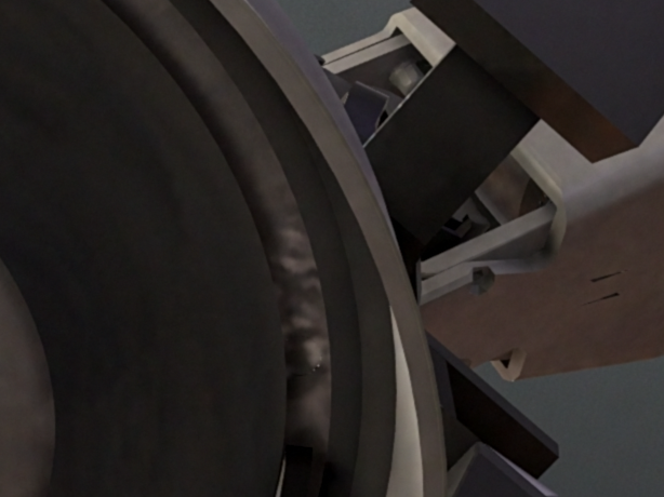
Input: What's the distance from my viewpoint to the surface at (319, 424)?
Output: around 16.2 cm
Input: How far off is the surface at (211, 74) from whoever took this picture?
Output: around 14.8 cm
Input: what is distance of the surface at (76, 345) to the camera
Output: around 15.3 cm
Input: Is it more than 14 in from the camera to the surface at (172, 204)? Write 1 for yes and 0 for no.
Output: 0
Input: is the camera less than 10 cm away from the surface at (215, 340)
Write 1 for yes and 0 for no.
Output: 0
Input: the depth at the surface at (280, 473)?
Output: around 16.5 cm
